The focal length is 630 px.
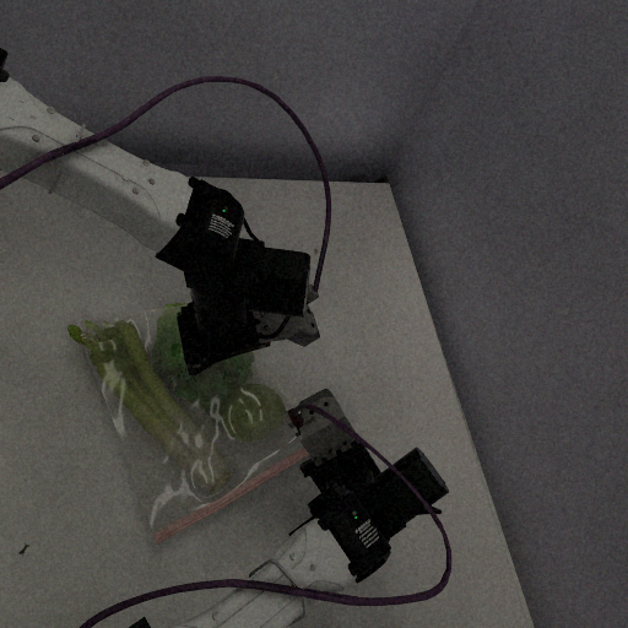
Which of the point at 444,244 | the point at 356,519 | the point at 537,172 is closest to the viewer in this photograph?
the point at 356,519

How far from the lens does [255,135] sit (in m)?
1.079

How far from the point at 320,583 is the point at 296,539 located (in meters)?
0.042

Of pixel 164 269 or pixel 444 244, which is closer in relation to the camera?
pixel 164 269

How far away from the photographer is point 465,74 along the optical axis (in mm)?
981

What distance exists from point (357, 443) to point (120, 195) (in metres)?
0.392

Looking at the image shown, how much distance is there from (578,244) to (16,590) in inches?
30.48

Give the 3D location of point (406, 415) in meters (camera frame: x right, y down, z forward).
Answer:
(0.142, 0.156, 0.963)

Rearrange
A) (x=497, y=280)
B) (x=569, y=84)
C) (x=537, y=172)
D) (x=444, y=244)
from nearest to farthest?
(x=569, y=84) → (x=537, y=172) → (x=497, y=280) → (x=444, y=244)

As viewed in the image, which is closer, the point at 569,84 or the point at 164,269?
the point at 569,84

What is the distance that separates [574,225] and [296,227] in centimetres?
47.1

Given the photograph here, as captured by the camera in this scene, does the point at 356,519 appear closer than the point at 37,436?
Yes

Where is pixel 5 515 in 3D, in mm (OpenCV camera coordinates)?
(-364, 238, 739)

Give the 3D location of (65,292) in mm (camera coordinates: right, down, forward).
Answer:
(-357, -31, 901)

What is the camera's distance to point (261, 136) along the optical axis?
3.559 feet

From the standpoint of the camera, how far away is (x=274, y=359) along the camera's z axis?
3.099 ft

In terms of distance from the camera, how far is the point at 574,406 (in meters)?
0.791

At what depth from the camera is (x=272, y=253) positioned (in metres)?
0.631

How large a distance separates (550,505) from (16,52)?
94.7 centimetres

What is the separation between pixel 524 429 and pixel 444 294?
0.904ft

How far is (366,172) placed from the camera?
122.6 centimetres

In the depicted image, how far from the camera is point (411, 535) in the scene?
87.1 centimetres

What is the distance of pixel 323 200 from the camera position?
1135mm
